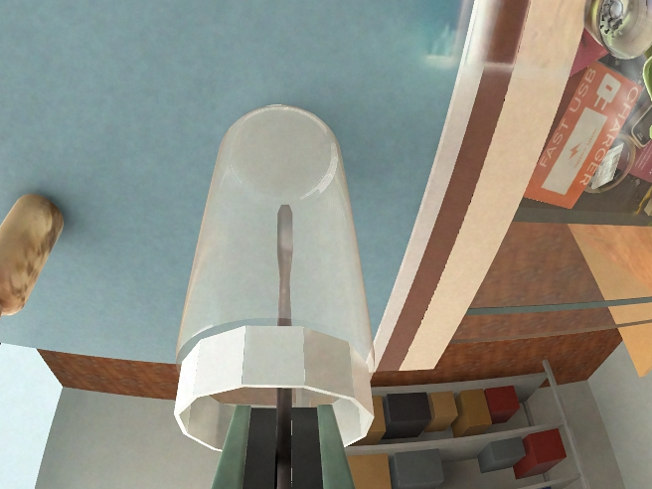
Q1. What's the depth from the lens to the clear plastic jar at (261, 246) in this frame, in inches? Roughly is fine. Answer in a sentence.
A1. The range from the camera to the clear plastic jar at (261, 246) is 5 in.

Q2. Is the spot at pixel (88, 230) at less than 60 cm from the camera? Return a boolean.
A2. True

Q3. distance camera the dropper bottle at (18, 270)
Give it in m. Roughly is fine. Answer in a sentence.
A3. The distance between the lens and the dropper bottle at (18, 270) is 0.20 m.

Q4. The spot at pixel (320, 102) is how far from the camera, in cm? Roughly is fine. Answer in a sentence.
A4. The spot at pixel (320, 102) has a depth from the camera of 22 cm.

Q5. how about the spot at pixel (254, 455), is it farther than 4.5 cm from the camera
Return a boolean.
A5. True

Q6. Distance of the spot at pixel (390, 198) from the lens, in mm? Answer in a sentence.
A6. The spot at pixel (390, 198) sits 266 mm from the camera.

